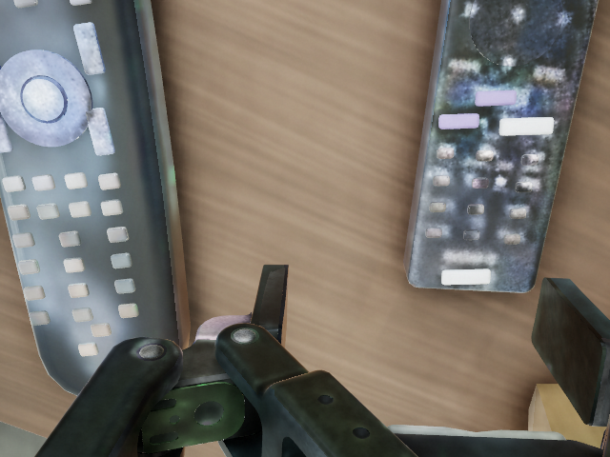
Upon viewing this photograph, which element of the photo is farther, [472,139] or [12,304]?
[12,304]

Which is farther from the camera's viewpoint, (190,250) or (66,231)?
(190,250)

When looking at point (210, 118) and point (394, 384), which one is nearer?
point (210, 118)

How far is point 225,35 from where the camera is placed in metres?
0.191

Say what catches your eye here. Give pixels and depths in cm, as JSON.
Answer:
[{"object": "small black remote control", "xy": [480, 146], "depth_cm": 18.3}]

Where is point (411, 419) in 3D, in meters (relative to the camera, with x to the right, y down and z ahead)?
(0.044, 0.079, 0.243)

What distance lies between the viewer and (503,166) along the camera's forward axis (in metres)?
0.185

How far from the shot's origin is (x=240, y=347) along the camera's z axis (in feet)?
0.381

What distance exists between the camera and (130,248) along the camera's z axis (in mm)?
191

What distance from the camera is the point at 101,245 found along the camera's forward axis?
191 mm

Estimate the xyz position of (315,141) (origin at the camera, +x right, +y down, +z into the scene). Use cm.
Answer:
(0.4, -3.0, 20.3)

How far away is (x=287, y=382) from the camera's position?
3.90 inches

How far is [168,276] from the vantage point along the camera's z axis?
7.75 inches

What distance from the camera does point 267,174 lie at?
20.7 centimetres

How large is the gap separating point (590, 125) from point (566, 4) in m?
0.047

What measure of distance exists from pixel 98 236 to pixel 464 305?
5.27 inches

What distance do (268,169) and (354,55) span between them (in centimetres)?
4.8

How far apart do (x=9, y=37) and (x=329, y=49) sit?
9.5 centimetres
